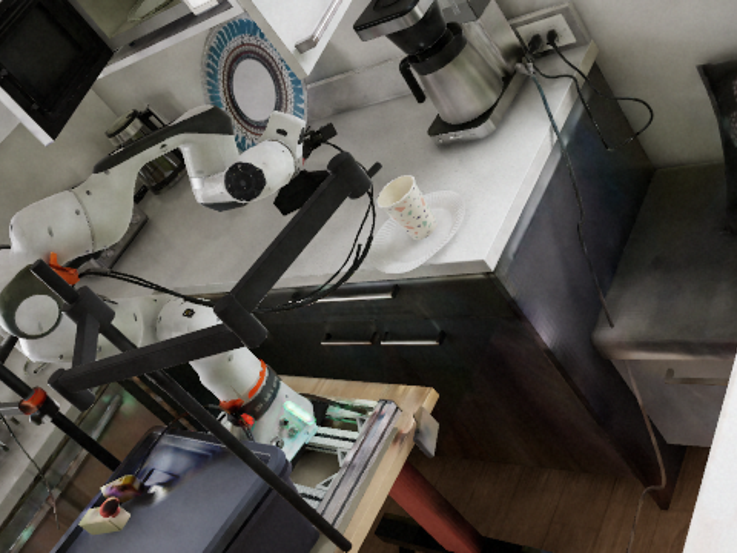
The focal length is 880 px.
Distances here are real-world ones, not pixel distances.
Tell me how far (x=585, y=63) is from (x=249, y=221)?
944mm

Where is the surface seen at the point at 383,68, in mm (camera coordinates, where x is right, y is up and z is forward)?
(37, 536, 2261)

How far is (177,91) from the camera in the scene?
2.779m

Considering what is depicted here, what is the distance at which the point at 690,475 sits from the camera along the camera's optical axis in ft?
6.978

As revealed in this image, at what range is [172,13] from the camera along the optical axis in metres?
1.955

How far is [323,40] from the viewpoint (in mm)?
1340

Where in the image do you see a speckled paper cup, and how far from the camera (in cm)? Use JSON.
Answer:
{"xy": [412, 205], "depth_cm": 171.1}

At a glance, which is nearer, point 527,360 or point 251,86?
point 527,360

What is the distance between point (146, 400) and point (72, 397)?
1377 millimetres

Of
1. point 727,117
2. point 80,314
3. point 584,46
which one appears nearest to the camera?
point 80,314

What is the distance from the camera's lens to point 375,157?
7.059 feet

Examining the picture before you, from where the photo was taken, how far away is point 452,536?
2.114 m

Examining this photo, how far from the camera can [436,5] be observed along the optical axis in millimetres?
1803

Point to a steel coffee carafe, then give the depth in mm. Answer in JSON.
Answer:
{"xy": [467, 88], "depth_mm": 1862}

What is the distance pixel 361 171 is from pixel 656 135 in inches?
53.67

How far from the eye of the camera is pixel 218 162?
1523mm

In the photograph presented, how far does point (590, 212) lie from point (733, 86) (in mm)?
375

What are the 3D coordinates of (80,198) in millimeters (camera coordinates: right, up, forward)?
(-466, 125, 1406)
